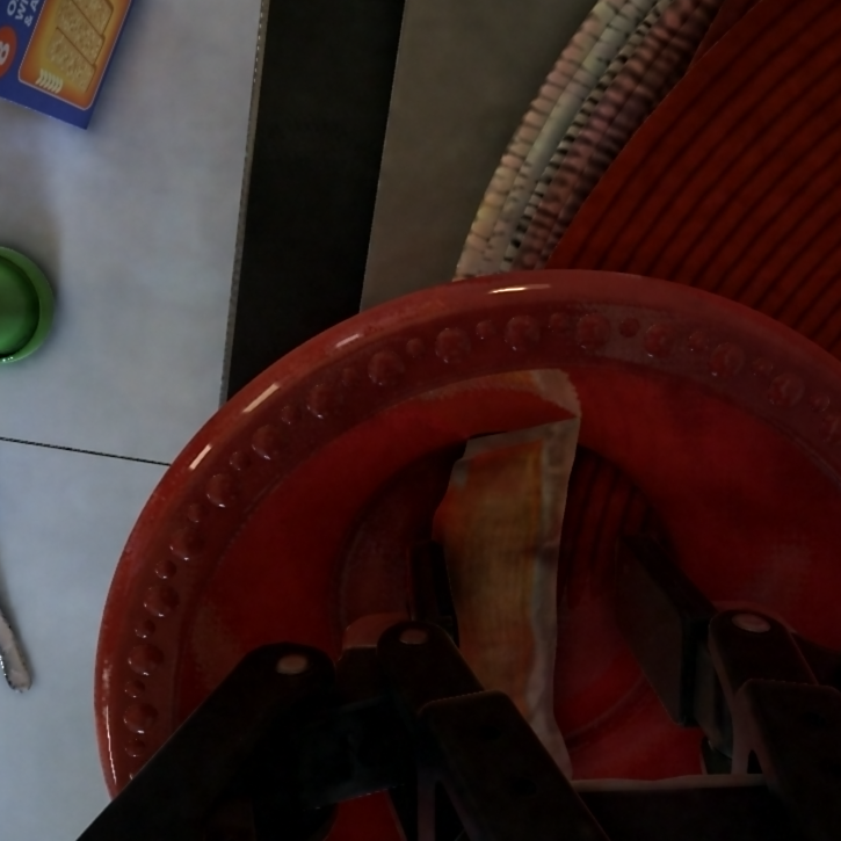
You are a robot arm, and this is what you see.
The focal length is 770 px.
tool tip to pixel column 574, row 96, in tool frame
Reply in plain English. From the current fingertip position, pixel column 574, row 96 is reached by moving 1.0 cm to the right, 10.2 cm up and 1.8 cm forward.
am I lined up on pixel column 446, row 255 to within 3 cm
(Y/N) N
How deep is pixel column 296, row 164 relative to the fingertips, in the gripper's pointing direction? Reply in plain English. The forward offset of pixel column 296, row 164 from the gripper's fingertips along the gripper's axis is 2.6 cm.
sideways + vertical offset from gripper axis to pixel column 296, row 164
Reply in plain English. Getting the TCP in line with pixel column 296, row 164 takes 4.9 cm to the left and 8.8 cm up.
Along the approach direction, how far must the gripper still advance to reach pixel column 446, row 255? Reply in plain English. The gripper's remaining advance to be level with pixel column 446, row 255 is 2.1 cm.
